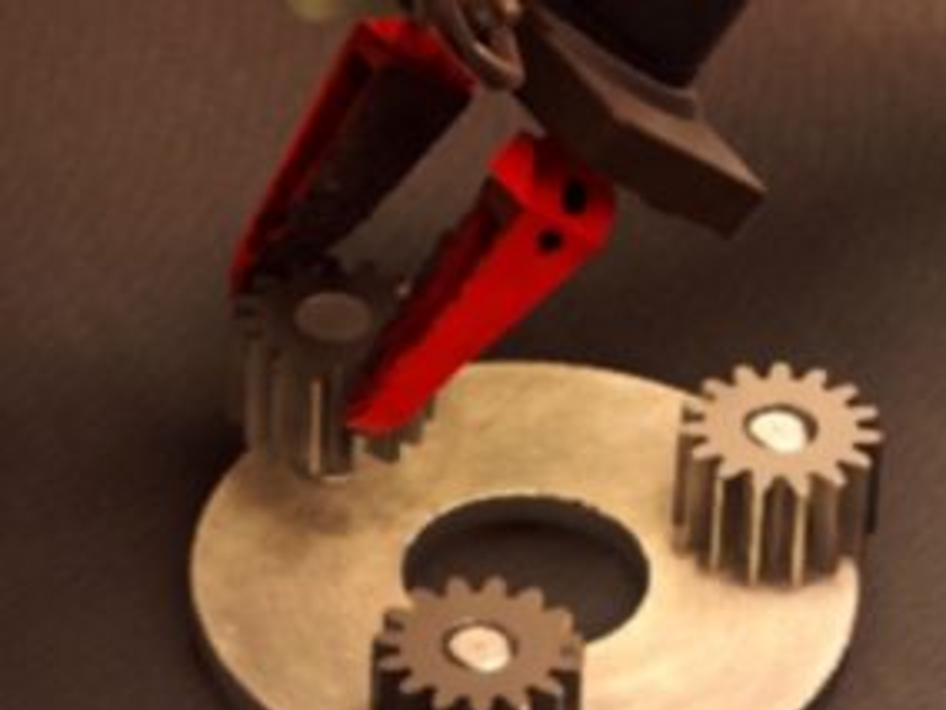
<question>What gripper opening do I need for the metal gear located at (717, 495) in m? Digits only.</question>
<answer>0.04</answer>
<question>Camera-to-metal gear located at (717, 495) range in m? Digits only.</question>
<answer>1.63</answer>
